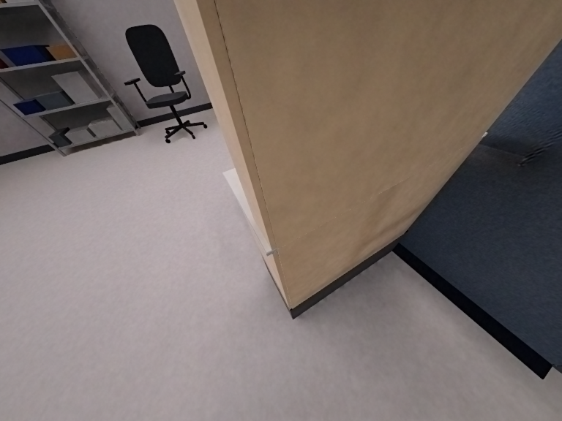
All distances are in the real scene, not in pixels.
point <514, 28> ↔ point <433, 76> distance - 5.6 inches
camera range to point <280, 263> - 12.5 inches
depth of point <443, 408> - 22.0 inches
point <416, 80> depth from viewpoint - 7.1 inches
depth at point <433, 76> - 7.5 inches
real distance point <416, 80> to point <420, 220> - 33.7 inches
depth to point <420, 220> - 32.0 inches
